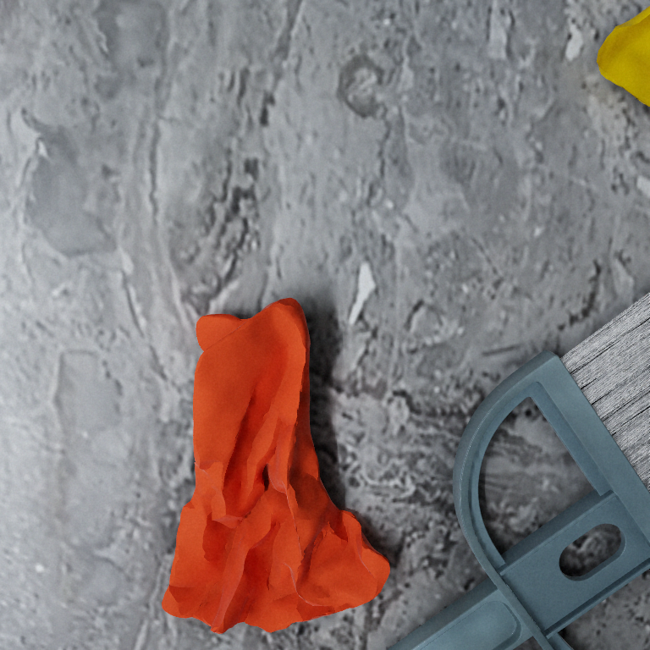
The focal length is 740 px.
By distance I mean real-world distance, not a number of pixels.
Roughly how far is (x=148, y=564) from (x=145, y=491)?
21mm

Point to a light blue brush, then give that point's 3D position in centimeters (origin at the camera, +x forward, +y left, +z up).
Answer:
[512,606], at (19.8, -5.0, -7.5)

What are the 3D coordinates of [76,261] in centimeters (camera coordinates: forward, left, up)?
(18.3, 6.1, 1.6)

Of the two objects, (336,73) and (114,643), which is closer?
(336,73)

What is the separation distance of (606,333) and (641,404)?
2.1 centimetres

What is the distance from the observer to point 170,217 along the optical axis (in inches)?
7.19

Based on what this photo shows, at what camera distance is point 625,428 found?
0.196 meters

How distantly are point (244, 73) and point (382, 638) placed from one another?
0.154 metres

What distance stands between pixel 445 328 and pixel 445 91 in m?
0.059

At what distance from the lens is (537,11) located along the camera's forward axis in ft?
0.592

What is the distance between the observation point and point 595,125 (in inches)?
7.33

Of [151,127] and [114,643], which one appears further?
[114,643]

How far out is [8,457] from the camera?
19.0 cm

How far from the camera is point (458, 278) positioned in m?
0.190

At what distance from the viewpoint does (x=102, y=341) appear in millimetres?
187

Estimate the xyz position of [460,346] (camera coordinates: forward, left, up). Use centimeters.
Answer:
(19.3, -3.5, -0.6)

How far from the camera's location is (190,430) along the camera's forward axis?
0.192 metres
